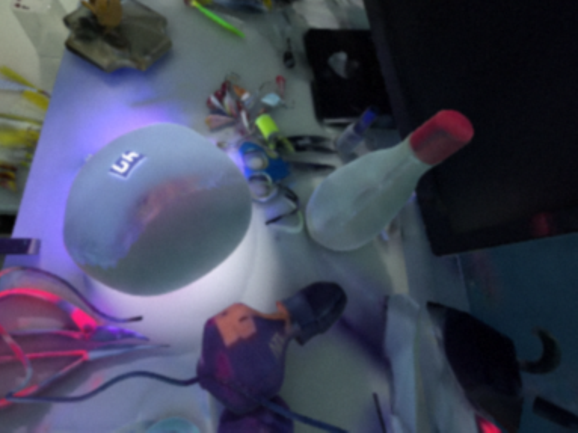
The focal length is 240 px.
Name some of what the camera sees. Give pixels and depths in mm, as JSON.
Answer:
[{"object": "black thread snips", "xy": [285, 147], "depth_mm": 338}, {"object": "white bottle", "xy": [338, 224], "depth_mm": 246}]

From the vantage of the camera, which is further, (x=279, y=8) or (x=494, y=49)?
(x=279, y=8)

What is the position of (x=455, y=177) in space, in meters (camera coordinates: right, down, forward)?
(0.139, -0.034, 0.226)

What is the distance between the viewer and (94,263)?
0.19 meters

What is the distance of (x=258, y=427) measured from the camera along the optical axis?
19.3cm

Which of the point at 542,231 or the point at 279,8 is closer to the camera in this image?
the point at 542,231

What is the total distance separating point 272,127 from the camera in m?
0.32

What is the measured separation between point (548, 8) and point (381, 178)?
140mm

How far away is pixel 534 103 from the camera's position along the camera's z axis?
6.98 inches

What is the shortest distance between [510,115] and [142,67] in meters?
0.40

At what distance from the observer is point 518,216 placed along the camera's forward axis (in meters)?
0.18

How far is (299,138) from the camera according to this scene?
13.65 inches

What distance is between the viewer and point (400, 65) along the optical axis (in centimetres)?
28.1

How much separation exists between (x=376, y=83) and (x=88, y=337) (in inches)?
19.21

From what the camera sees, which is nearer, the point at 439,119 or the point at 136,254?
the point at 439,119

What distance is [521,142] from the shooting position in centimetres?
18.4

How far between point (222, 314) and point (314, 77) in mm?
370

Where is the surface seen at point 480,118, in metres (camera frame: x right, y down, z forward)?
(0.147, -0.077, 0.207)
